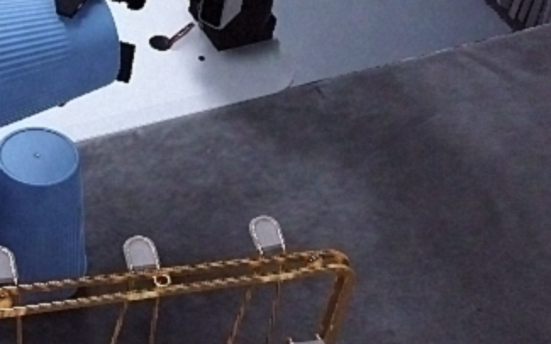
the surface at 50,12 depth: 2.7 feet
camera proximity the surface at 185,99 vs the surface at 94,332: the surface at 94,332
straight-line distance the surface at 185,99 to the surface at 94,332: 0.8 feet
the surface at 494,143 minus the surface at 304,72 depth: -3.9 feet
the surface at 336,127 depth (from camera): 4.1 feet
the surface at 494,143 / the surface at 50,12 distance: 1.7 feet
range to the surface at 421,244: 3.8 feet
